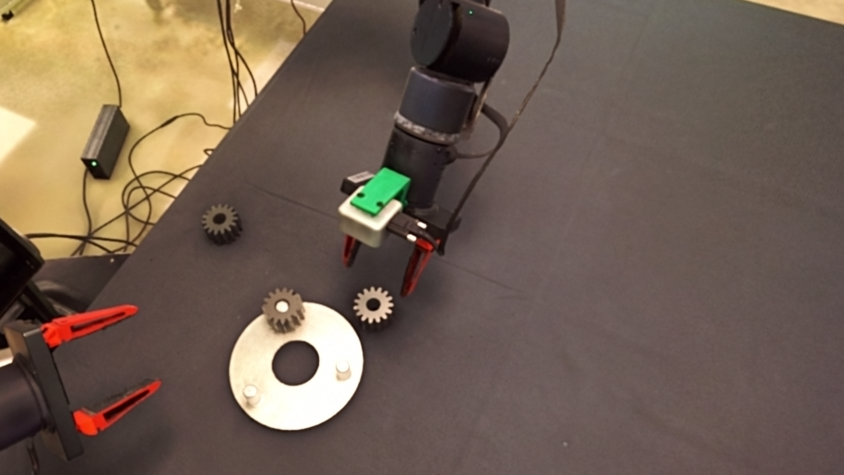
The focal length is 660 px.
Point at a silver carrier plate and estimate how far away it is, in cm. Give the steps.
Location: (268, 407)
Edges: (231, 387), (361, 349)
Size in the image = √((361 - 231)² + (387 - 349)²) = 135 px
Actual size ≈ 13.7 cm
Distance from the camera = focal length · actual size / size in the image = 660 · 13.7 / 135 = 67.0 cm
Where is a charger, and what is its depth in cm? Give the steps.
Location: (112, 123)
Edges: (92, 175), (119, 107)
Size in the image = √((119 - 92)² + (175 - 107)²) = 73 px
Actual size ≈ 22.8 cm
Distance from the camera = focal length · actual size / size in the image = 660 · 22.8 / 73 = 206.1 cm
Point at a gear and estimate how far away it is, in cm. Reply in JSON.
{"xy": [287, 323], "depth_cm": 68.8}
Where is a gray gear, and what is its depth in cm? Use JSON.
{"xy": [227, 230], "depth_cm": 75.2}
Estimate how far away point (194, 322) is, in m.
0.722
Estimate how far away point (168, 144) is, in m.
2.044
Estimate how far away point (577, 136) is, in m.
0.816
